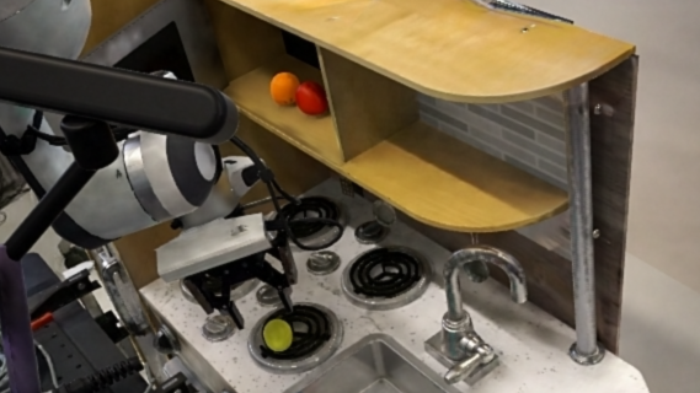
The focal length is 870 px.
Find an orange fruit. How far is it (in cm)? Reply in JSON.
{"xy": [286, 85], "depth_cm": 117.8}
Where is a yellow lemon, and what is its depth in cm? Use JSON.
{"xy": [276, 333], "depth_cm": 116.0}
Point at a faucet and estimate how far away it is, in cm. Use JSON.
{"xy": [460, 256], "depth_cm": 100.3}
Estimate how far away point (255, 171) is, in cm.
104.9
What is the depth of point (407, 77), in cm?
84.5
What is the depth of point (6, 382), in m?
0.99
